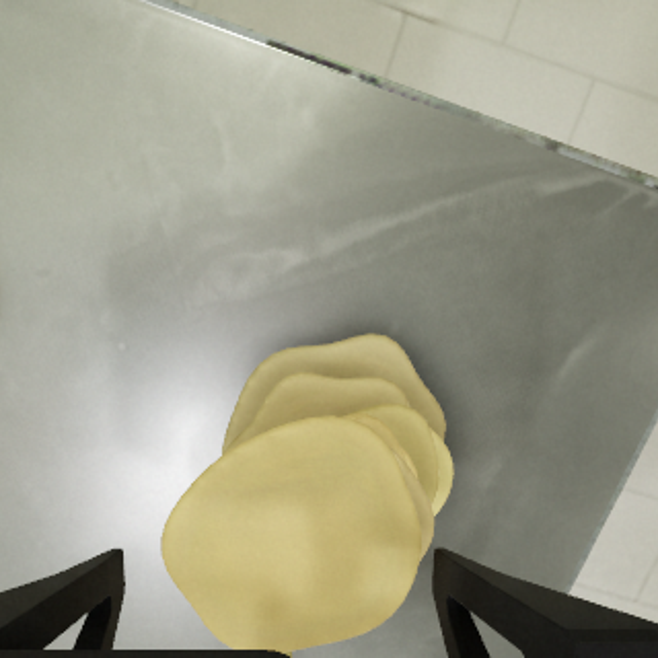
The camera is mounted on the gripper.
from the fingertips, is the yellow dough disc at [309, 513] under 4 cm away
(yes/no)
yes
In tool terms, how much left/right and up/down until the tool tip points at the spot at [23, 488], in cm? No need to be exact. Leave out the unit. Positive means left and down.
9, 0
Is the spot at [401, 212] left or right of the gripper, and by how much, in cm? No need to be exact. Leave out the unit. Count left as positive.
-4
